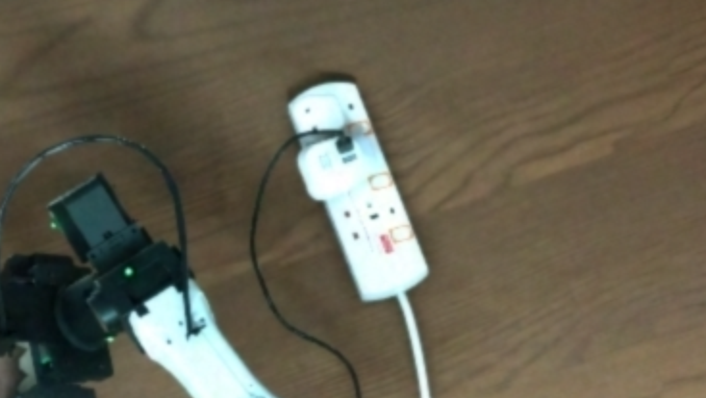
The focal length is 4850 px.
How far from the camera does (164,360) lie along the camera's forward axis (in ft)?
13.161

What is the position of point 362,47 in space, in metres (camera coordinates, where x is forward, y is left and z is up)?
(4.506, -0.009, 0.141)

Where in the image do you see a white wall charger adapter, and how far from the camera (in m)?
(333,175), 4.408 m

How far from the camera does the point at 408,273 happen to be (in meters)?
4.415

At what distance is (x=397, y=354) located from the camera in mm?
4419

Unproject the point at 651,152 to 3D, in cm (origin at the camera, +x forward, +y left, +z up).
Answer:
(447.1, -27.4, 4.2)

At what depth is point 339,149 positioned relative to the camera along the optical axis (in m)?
4.396

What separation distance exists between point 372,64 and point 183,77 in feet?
0.575

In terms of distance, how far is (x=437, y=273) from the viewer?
14.568 feet

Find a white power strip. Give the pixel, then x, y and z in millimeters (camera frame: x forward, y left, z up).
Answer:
[370, 245], at (4422, -16, -42)

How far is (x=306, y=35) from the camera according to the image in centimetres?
451.0

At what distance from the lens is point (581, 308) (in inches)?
174.35

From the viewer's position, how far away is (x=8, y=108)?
449.4 centimetres

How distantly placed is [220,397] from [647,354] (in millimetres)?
603

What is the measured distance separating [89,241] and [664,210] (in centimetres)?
62.7

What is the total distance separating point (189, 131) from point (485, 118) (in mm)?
274
